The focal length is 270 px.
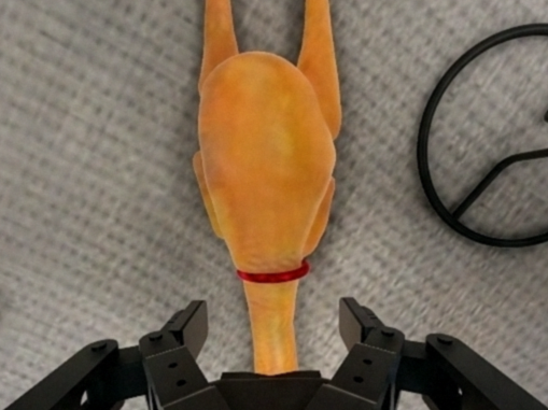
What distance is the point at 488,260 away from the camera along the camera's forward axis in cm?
17.2

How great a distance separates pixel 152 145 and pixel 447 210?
0.619 feet

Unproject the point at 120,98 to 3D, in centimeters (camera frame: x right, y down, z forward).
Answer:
(-9.4, -6.0, 17.4)

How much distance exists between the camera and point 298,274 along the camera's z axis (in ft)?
0.45

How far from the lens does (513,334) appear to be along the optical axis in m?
0.17

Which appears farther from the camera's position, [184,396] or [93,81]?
[93,81]

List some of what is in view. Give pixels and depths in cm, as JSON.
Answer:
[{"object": "orange rubber chicken", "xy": [268, 183], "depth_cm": 11.8}]

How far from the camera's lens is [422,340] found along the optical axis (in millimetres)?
173

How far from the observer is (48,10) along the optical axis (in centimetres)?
17.4

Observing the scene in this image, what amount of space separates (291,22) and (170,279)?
174 mm

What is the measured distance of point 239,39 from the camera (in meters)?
0.17

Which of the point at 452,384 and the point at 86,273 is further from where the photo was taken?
the point at 86,273

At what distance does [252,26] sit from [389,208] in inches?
5.35

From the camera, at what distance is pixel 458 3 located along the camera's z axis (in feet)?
0.56

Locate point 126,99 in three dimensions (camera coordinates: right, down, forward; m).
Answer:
(-0.090, -0.060, 0.174)

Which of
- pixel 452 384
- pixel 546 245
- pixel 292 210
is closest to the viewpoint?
pixel 452 384

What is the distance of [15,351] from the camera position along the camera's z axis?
0.574 feet

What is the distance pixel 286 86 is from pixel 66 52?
0.464 ft
